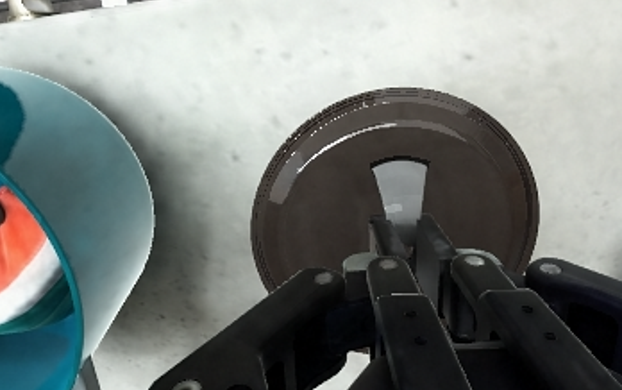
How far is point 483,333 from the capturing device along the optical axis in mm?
106

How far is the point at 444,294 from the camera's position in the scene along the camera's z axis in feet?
0.45

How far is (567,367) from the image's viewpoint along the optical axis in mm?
80

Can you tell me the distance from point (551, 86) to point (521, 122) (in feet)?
0.06

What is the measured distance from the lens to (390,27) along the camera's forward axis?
0.17 meters

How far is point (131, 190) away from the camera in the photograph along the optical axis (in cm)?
16.1

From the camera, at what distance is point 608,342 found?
0.383ft

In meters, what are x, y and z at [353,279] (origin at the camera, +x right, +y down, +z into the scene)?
(0.012, 0.024, 0.131)

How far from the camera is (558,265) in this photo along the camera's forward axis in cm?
12.2

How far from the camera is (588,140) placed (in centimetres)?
18.9

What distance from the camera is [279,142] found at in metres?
0.19

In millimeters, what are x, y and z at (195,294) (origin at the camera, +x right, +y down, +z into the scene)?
(-52, 45, 211)

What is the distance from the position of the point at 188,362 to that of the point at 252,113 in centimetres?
11.2

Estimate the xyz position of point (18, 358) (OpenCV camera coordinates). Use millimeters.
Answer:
(-112, 63, 179)
